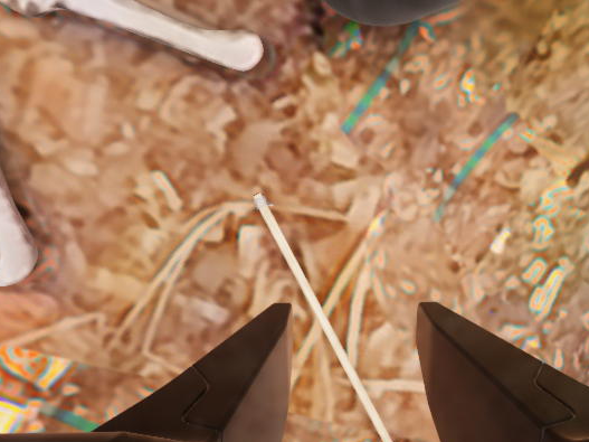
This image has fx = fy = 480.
I'm trying to figure out if the spot at pixel (236, 407) or the spot at pixel (107, 394) is closer to the camera. Which?
the spot at pixel (236, 407)
Please tell me the depth of the thin wooden stick located at (264, 210) as seen from the camera. Use cm. Round it.
26 cm
Compute the depth of the spot at pixel (307, 218) in camera coordinates. Use cm. Round it.
27 cm
Distance of the spot at pixel (119, 95) from the lens, in cm? Round it.
24 cm
Guess how far the spot at pixel (494, 9) is from the lens. Use cm. Round it.
26 cm
For this image, is the spot at pixel (182, 169) less than 40 cm away from the camera?
yes
Find out if the spot at pixel (336, 135) is farther than 10 cm from the camera
yes
